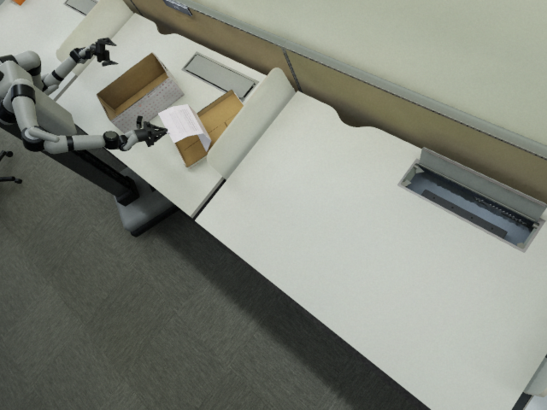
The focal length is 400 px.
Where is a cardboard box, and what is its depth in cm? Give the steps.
Position in the image: (149, 84)
Edge pixels: (107, 118), (169, 72)
Size in pixels = sqrt((169 - 107)^2 + (118 - 72)^2) = 77 px
Physical size ≈ 41.2 cm
Distance from the camera = focal length * physical size / size in pixels = 400 * 41.2 / 77 = 214.0 cm
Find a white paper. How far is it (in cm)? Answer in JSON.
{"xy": [183, 122], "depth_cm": 188.6}
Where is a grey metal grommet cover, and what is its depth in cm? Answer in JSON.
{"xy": [225, 76], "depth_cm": 215.2}
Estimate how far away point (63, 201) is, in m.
3.23
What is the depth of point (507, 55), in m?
1.07
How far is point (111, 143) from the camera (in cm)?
171.8
